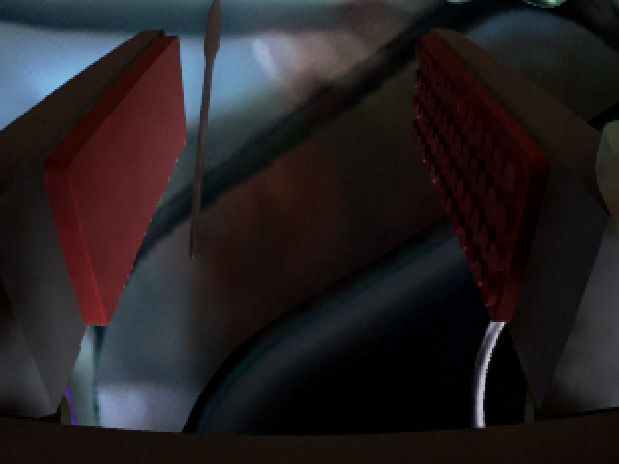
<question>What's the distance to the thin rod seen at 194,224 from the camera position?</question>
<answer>I'd estimate 18.4 cm.</answer>
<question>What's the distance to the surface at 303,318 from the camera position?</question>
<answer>I'd estimate 14.2 cm.</answer>
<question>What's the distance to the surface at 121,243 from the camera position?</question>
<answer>I'd estimate 6.7 cm.</answer>
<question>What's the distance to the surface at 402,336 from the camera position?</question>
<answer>I'd estimate 17.3 cm.</answer>
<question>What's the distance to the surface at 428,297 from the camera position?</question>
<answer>I'd estimate 16.7 cm.</answer>
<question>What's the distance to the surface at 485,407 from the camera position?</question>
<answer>I'd estimate 17.6 cm.</answer>
